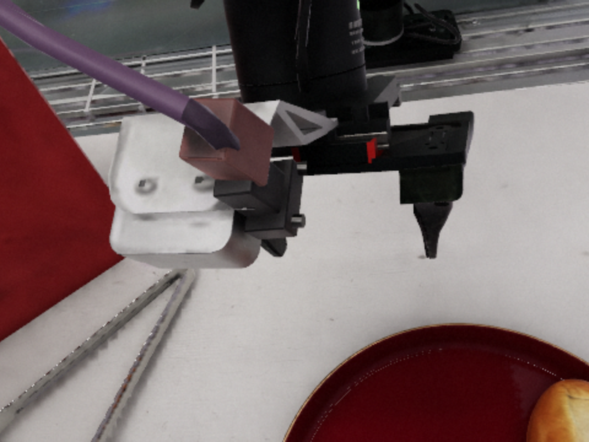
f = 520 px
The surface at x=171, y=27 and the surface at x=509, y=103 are 0.471 m apart.
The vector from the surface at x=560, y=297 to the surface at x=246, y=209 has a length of 0.407 m.
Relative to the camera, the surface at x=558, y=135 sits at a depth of 0.555 m.
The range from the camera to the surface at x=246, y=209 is 0.145 m.
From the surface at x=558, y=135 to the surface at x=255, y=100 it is 0.454 m.
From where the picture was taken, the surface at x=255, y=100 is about 0.216 m away.
